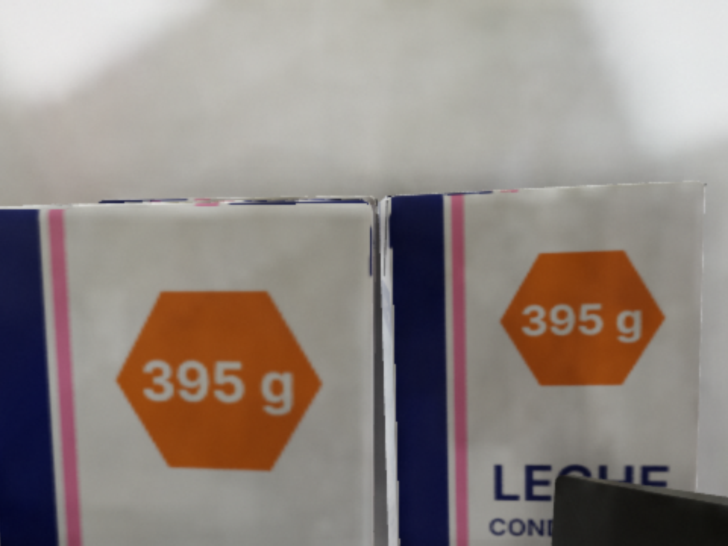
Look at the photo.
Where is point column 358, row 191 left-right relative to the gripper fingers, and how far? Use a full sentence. For the fingers to line up with point column 358, row 191, the hand should shift 2.5 cm right.
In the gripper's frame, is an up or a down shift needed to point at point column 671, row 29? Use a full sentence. To aim directly at point column 671, row 29, the end effector must shift, in its own frame, up.
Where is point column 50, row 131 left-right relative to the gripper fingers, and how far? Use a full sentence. For the fingers to line up with point column 50, row 131, the hand should shift 6.4 cm left.
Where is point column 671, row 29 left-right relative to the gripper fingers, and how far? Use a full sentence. For the fingers to line up with point column 671, row 29, the hand should shift 10.2 cm right.
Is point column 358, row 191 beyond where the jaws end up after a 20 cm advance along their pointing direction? no
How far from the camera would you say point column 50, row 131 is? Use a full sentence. The distance from the camera to point column 50, row 131 is 16.6 cm.
